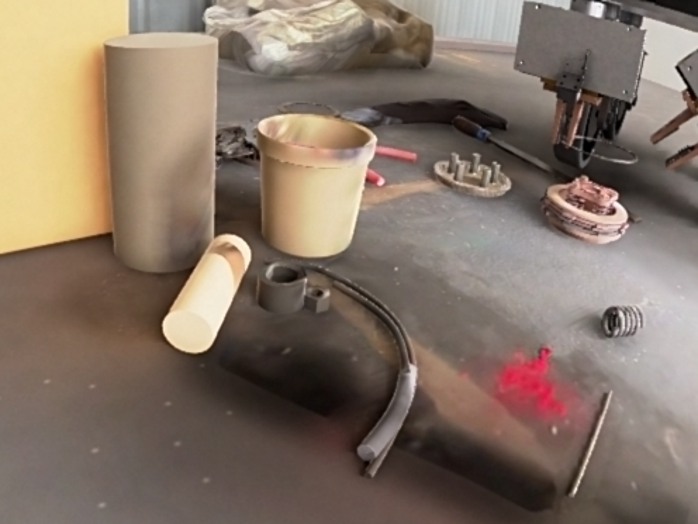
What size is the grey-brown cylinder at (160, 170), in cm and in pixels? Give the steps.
True size ~ 19.8 cm
Edge pixels: (160, 32), (160, 271)
Apparent size = 271 - 32 = 239 px
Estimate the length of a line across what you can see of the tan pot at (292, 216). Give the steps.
True size ~ 9.2 cm
Edge pixels: (260, 185), (362, 185)
Apparent size = 362 - 260 = 102 px
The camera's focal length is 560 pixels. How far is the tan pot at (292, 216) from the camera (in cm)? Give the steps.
Distance = focal length * true size / apparent size = 560 * 9.2 / 102 = 50.5 cm
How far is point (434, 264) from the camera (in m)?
0.516
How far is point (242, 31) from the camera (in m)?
1.229
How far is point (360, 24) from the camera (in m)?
1.178
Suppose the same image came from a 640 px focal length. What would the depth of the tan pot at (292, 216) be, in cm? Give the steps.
Distance = focal length * true size / apparent size = 640 * 9.2 / 102 = 57.7 cm
